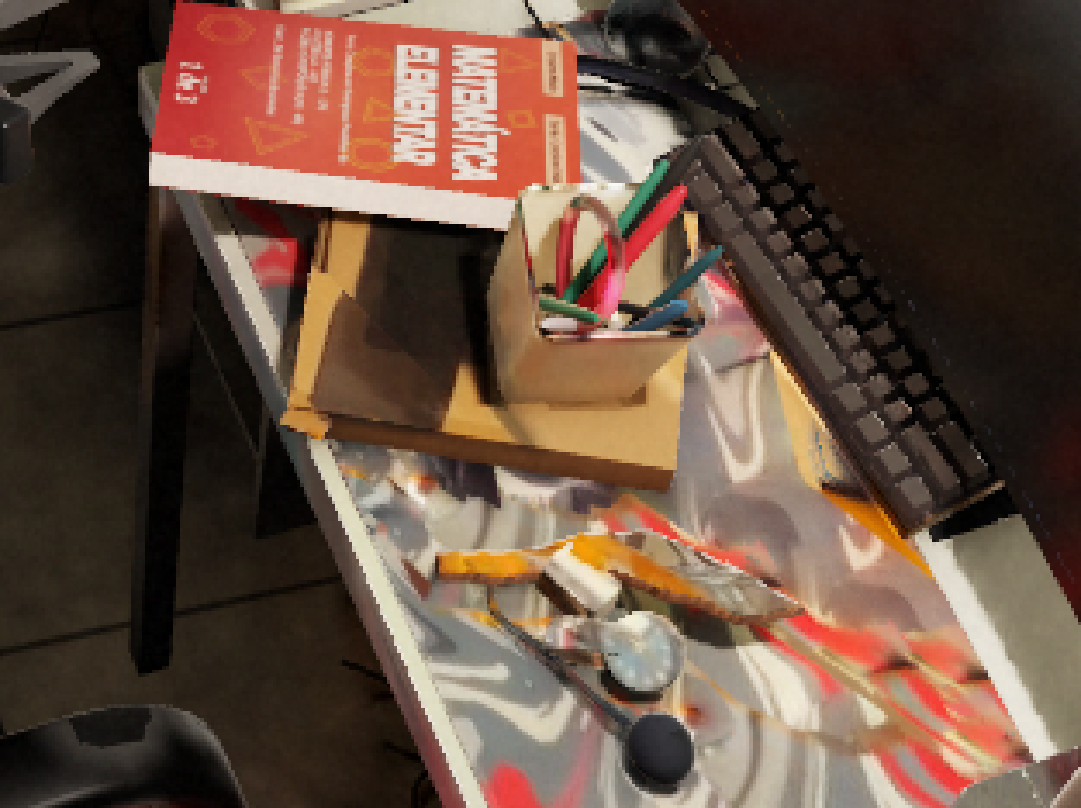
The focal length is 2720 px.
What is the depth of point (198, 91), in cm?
158.7
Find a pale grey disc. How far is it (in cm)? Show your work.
Position in the image: (644, 654)
Edges: (546, 652), (683, 652)
Apparent span = 683 - 546 = 137 px
True span ≈ 7.5 cm
Depth = focal length × true span / apparent span = 2720 × 7.5 / 137 = 148.9 cm
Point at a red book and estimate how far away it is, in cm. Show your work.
Position in the image: (457, 143)
Edges: (159, 96), (580, 140)
Apparent span = √((580 - 159)² + (140 - 96)²) = 423 px
True span ≈ 24.7 cm
Depth = focal length × true span / apparent span = 2720 × 24.7 / 423 = 158.8 cm
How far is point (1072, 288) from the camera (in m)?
1.346
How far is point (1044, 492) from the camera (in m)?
1.425
